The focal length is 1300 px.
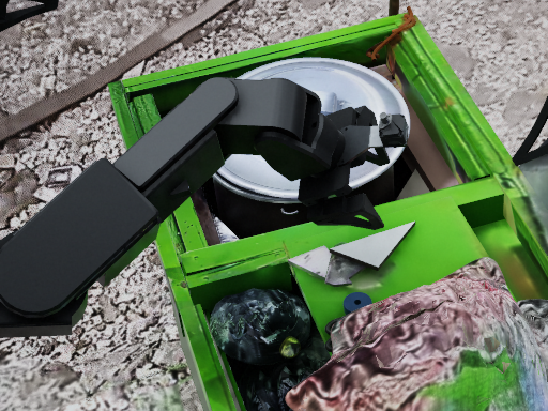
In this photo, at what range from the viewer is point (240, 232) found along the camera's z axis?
167.5 centimetres

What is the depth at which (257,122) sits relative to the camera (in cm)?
130.0

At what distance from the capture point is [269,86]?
132.0cm

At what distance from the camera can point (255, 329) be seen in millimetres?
1467

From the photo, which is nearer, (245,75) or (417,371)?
(417,371)

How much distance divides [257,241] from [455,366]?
0.336 m

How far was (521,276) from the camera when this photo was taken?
1.510 m

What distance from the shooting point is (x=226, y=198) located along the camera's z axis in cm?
165.4

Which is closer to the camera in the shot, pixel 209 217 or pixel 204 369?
pixel 204 369

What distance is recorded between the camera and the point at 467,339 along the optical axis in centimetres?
128.8

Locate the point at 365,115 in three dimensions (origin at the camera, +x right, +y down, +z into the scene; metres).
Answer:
(0.099, -0.098, 1.403)

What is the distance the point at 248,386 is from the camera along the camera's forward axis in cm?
147.0

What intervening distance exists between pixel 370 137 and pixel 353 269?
0.188 m

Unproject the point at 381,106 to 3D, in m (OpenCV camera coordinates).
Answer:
(0.136, -0.126, 1.642)

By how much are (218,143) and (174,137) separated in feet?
0.163

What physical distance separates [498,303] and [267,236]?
316 millimetres

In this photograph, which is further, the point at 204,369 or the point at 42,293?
the point at 204,369
